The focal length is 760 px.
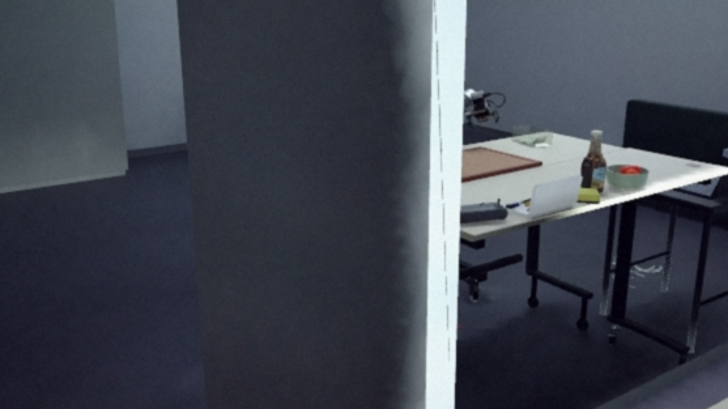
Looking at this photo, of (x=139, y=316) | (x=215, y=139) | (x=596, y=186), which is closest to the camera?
(x=215, y=139)

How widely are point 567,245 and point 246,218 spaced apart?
2631 millimetres

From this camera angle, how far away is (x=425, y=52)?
1719mm

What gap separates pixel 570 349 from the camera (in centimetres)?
301.9

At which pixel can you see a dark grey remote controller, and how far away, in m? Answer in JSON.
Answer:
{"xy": [493, 209], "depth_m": 2.068}

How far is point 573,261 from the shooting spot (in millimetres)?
3922

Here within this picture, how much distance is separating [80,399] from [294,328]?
1077mm

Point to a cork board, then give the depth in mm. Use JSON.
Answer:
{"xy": [505, 163], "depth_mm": 2655}

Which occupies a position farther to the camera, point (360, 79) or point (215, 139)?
point (215, 139)

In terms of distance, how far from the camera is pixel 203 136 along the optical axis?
1.905 meters

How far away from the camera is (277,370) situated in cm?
206.6

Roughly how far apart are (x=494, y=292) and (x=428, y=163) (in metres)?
1.882

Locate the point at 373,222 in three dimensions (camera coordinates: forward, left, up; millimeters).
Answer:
(1872, -22, -45)

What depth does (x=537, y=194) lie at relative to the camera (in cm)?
207.1

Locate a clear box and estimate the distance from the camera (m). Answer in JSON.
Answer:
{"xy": [535, 139], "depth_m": 2.947}

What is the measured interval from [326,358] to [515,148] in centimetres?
131.6

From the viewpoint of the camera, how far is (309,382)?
205.3 centimetres

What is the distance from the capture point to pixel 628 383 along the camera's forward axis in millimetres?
2776

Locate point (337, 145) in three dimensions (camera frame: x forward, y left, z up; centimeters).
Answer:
(183.4, 6.3, 14.2)

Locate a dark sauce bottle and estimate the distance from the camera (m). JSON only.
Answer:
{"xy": [596, 170], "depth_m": 2.308}

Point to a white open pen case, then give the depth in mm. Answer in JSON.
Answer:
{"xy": [565, 192], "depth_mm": 2148}

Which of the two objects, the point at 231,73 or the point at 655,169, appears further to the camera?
the point at 655,169

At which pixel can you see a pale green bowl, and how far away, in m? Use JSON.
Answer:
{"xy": [642, 177], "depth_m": 2.347}
